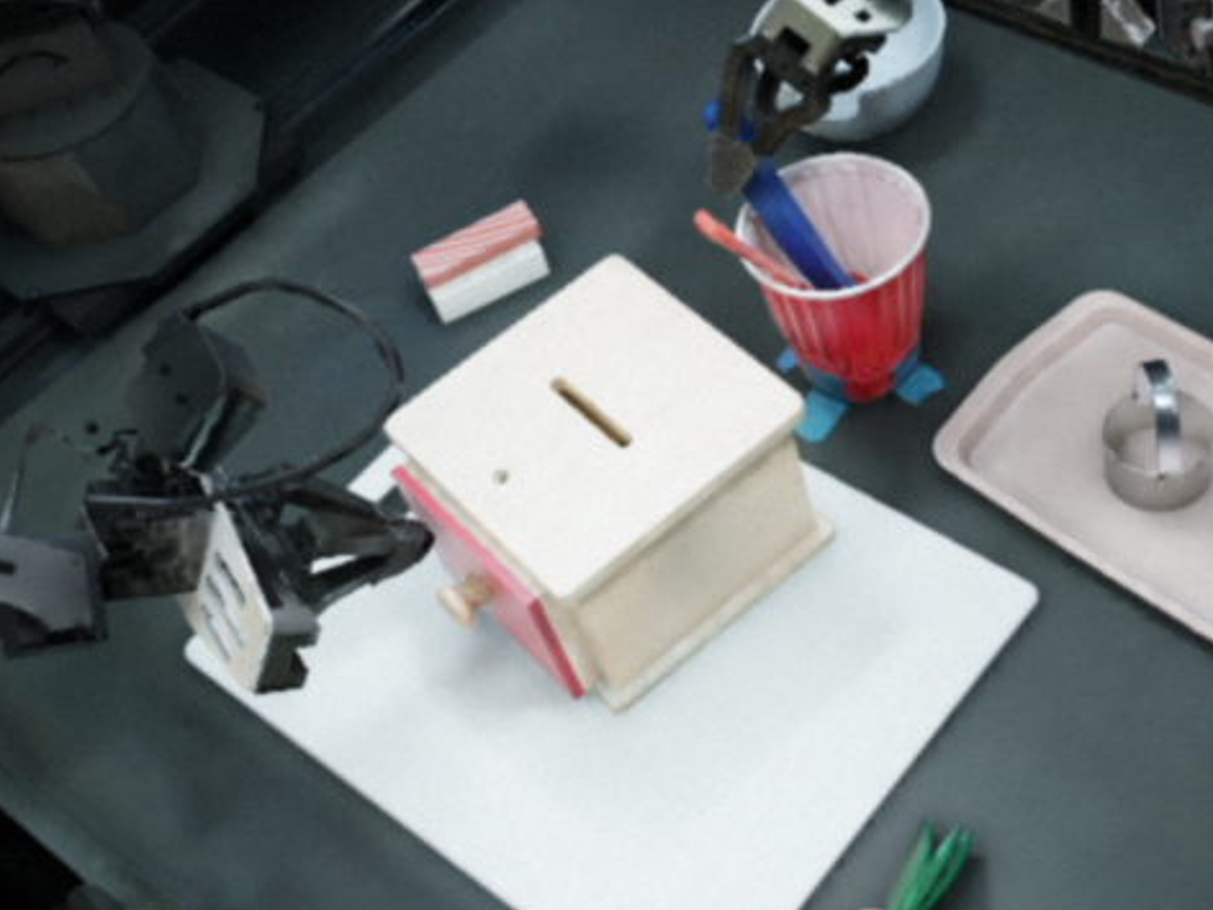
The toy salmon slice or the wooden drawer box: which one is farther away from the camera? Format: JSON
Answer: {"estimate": "toy salmon slice"}
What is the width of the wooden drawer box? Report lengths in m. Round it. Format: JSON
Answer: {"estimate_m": 0.19}
